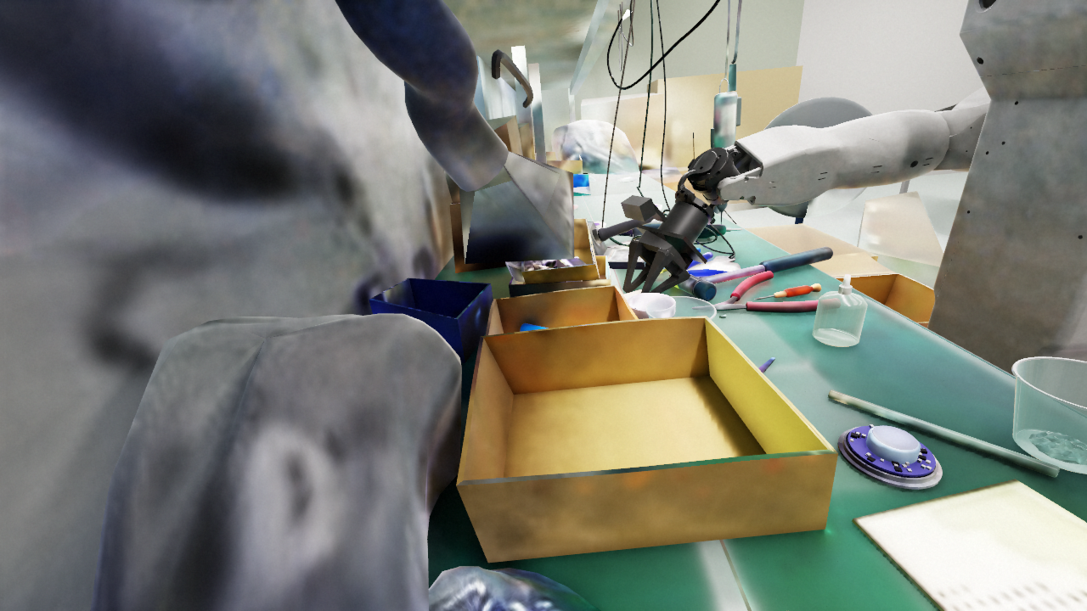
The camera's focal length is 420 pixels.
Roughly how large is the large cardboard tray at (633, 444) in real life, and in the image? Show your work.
Real span: about 23.2 cm
Opposite edges: (462, 451), (805, 416)
Apparent span = sqrt((805 - 462)^2 + (451 - 416)^2) = 345 px
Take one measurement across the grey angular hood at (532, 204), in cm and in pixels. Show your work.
Real span: about 15.3 cm
Opposite edges: (460, 208), (573, 203)
Apparent span = sqrt((573 - 460)^2 + (208 - 203)^2) = 113 px
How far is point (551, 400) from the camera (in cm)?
42.5
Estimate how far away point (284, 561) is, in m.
0.16
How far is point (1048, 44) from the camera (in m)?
0.43
